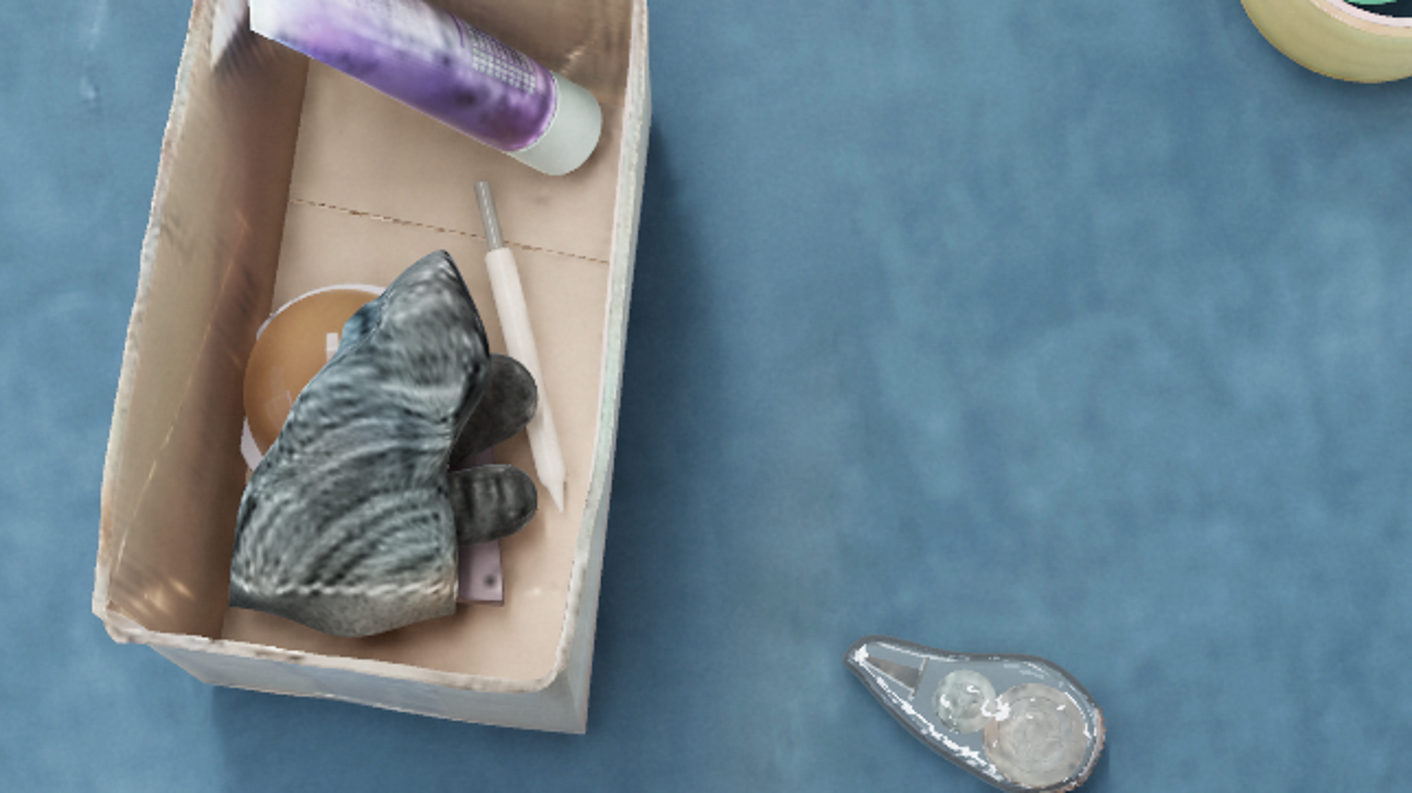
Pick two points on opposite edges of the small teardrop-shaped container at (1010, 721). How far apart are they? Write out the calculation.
True size ≈ 7.2 cm
Opposite edges: (884, 705), (1104, 734)
Size in the image = √((1104 - 884)² + (734 - 705)²) = 222 px
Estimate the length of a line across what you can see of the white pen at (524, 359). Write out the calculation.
True size ≈ 11.8 cm
Opposite edges: (480, 182), (562, 512)
Size in the image = √((562 - 480)² + (512 - 182)²) = 340 px
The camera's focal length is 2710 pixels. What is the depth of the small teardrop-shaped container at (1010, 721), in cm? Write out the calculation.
Depth = focal length · true size / size in the image = 2710 · 7.2 / 222 = 87.9 cm
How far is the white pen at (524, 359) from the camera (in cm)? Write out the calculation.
Depth = focal length · true size / size in the image = 2710 · 11.8 / 340 = 94.1 cm
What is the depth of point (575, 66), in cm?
92.7
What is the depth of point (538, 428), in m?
0.916
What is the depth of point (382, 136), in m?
0.959
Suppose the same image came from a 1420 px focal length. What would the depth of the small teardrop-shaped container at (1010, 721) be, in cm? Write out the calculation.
Depth = focal length · true size / size in the image = 1420 · 7.2 / 222 = 46.1 cm
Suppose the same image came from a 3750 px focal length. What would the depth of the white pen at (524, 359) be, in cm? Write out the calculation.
Depth = focal length · true size / size in the image = 3750 · 11.8 / 340 = 130.1 cm
